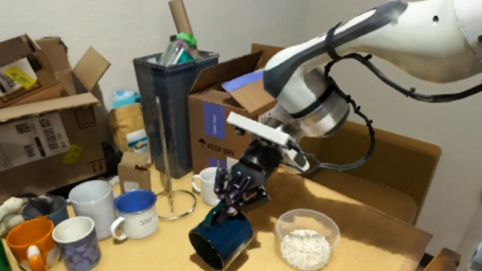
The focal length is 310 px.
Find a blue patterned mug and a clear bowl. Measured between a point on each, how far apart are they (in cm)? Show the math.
Blue patterned mug: at (66, 237), depth ≈ 67.2 cm
Clear bowl: at (290, 251), depth ≈ 64.9 cm
Gap in the image plane ≈ 48.7 cm
Depth gap = 67.2 − 64.9 = 2.3 cm
Straight-line distance = √(gap in the image plane² + depth gap²) = √(48.7² + 2.3²) = 48.8 cm
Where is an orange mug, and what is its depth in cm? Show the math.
Position in the image: (37, 233)
Edges: (24, 222), (48, 270)
Size in the image = √((48 − 24)² + (270 − 222)²) = 54 px
Actual size ≈ 11.5 cm
Distance = focal length × actual size ÷ size in the image = 310 × 11.5 ÷ 54 = 66.0 cm
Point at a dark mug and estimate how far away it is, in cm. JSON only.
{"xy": [231, 244], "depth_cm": 58.4}
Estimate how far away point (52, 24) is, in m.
0.795
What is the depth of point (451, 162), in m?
1.386
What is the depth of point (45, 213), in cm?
75.2
